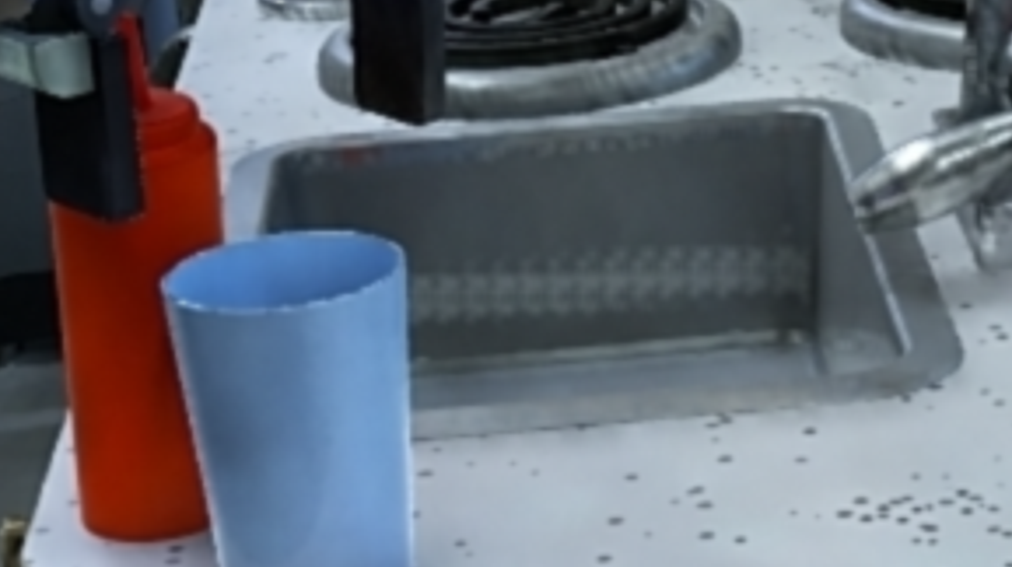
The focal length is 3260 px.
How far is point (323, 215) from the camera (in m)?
0.96
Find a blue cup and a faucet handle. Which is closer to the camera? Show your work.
Blue cup: at (334, 418), depth ≈ 63.2 cm
Faucet handle: at (922, 176), depth ≈ 80.0 cm
Compare the depths: 63.2 < 80.0
Closer to the camera: blue cup
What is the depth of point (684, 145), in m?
0.96
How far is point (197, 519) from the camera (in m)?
0.69
